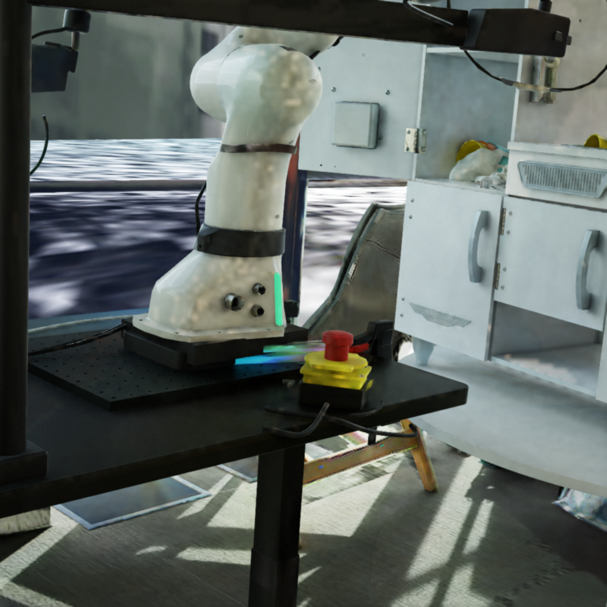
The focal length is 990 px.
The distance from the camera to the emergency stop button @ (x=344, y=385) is one hundred twenty-two centimetres.
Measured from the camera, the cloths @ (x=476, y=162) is one hundred eighty-six centimetres away.
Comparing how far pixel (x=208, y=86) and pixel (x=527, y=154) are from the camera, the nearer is pixel (x=208, y=86).
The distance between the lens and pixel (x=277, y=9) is ninety-three centimetres.
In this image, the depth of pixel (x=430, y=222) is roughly one hundred eighty-five centimetres.
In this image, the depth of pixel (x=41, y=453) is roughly ninety-three centimetres.
